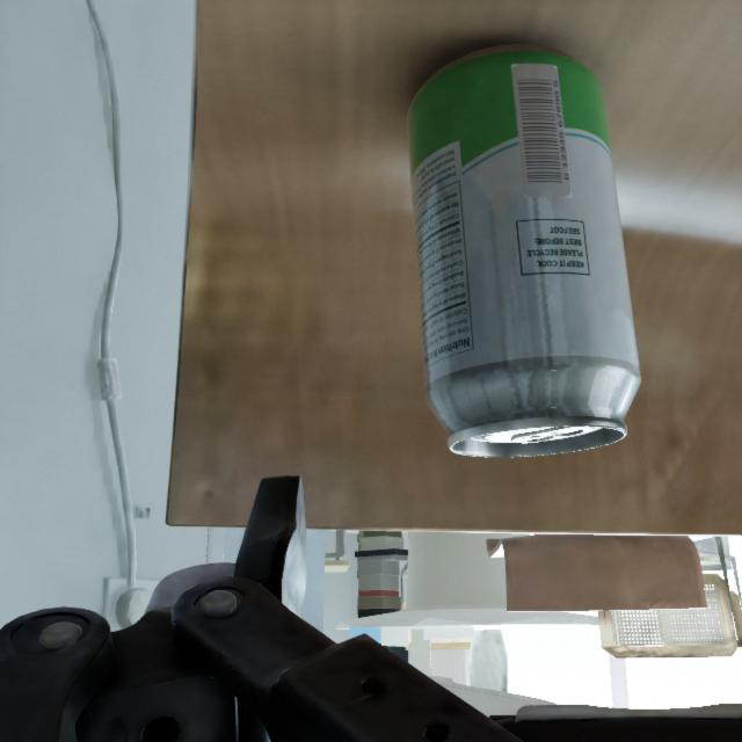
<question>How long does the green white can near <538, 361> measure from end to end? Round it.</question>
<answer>approximately 13 cm</answer>
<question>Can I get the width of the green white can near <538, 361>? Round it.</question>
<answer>approximately 6 cm</answer>
